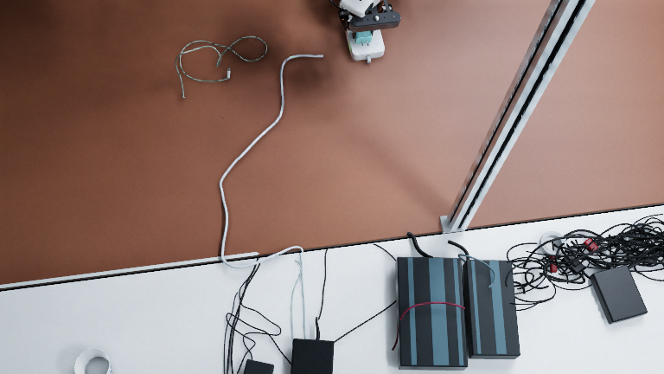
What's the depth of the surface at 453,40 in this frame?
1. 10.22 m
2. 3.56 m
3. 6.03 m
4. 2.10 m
4.
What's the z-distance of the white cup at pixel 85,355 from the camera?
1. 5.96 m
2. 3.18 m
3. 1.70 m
3.
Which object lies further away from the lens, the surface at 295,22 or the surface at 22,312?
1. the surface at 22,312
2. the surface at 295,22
2.
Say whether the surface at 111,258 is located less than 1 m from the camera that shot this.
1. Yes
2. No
2.
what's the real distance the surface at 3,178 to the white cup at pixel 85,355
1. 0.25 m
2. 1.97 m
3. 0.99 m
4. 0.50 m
4.
